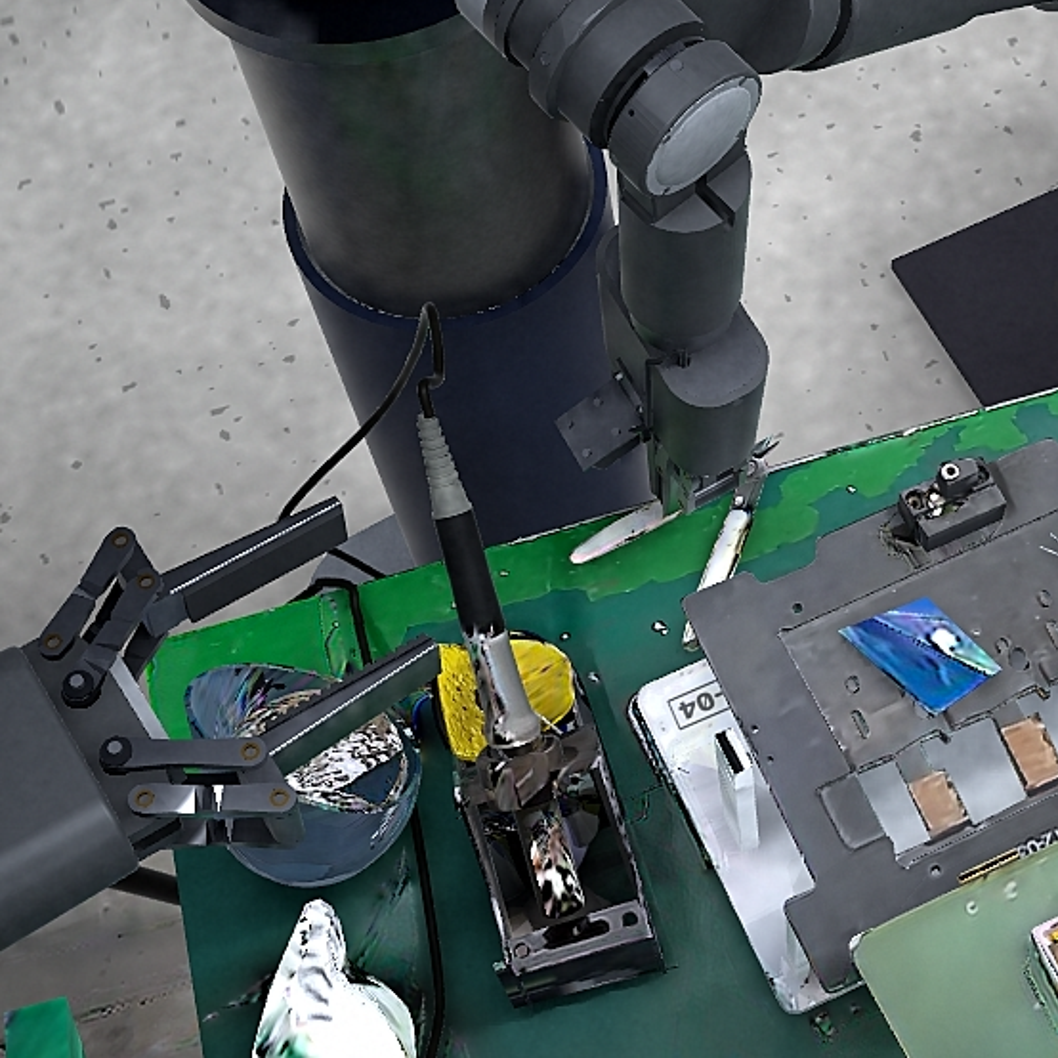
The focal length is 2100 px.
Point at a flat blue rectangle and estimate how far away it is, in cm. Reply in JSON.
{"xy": [944, 650], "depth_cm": 88.1}
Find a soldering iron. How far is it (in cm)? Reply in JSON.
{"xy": [491, 638], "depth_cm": 89.1}
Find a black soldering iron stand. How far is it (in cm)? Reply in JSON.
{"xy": [564, 848], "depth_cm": 91.1}
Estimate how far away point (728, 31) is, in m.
0.771
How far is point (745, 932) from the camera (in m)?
0.943
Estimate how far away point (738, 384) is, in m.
0.831
